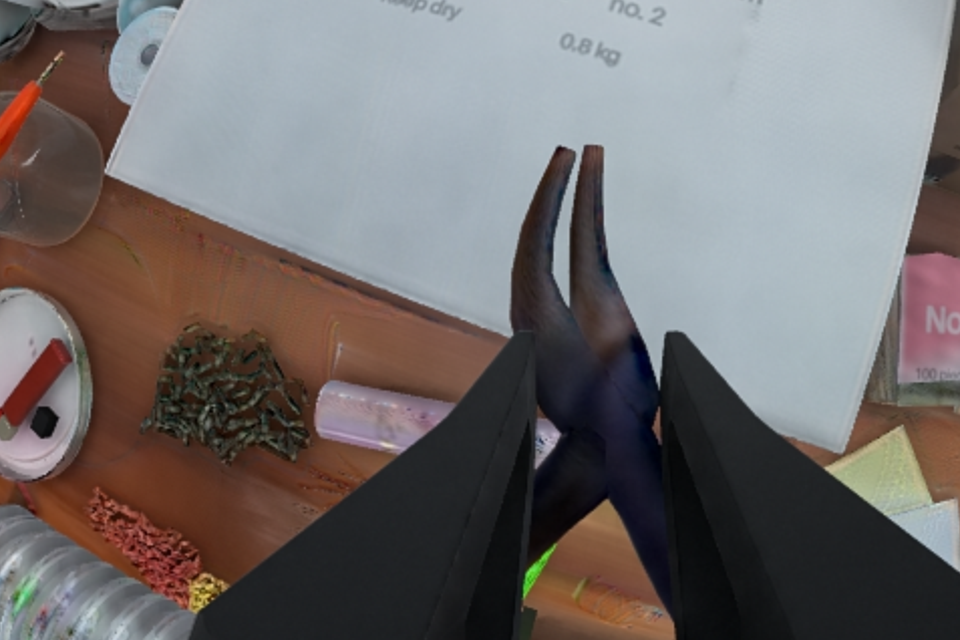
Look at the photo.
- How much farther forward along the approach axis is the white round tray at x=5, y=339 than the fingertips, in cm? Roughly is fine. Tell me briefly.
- Approximately 16 centimeters.
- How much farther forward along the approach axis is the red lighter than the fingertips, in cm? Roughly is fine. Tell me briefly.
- Approximately 14 centimeters.
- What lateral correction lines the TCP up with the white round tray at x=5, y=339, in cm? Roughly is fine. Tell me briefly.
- Probably 36 centimeters to the left.
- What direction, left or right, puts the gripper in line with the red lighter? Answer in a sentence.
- Pretty sure it's left.
